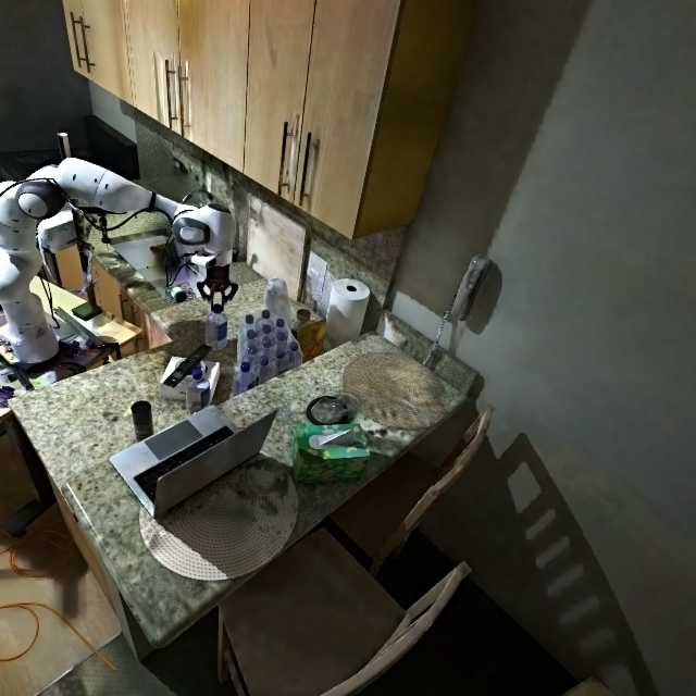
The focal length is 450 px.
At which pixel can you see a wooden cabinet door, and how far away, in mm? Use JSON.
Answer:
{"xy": [355, 100], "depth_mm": 1177}

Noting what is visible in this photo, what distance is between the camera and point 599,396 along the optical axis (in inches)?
51.95

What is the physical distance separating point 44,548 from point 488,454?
1.848 meters

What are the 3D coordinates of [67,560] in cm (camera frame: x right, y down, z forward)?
(-115.1, 87.4, 186.0)

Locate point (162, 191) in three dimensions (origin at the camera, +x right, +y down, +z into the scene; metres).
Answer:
(-1.099, -0.925, 2.683)

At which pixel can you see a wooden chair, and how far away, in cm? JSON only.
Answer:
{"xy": [305, 621], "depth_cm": 123.9}

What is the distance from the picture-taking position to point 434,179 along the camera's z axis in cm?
144.9

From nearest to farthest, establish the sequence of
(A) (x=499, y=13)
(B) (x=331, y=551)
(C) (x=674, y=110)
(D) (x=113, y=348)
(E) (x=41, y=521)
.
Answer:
(C) (x=674, y=110), (A) (x=499, y=13), (B) (x=331, y=551), (D) (x=113, y=348), (E) (x=41, y=521)

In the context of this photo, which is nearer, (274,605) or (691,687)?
(274,605)

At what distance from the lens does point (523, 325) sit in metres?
1.409

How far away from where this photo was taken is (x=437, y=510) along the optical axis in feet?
6.551

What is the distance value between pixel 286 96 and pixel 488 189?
2.163 ft

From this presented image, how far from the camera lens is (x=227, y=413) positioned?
135.8 cm

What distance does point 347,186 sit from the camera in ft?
4.259

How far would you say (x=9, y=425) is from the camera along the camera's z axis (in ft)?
5.226

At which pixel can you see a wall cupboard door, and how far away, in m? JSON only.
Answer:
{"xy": [109, 65], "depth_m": 2.019}

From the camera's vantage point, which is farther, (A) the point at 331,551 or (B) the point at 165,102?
(B) the point at 165,102

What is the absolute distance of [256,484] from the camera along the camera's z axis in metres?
1.187

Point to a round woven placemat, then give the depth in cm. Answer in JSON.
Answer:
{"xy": [390, 390], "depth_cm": 156.6}

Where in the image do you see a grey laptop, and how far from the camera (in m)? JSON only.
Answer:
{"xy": [181, 475], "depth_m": 0.975}

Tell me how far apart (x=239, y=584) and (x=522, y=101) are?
4.532 ft

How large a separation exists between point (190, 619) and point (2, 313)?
157.4 centimetres
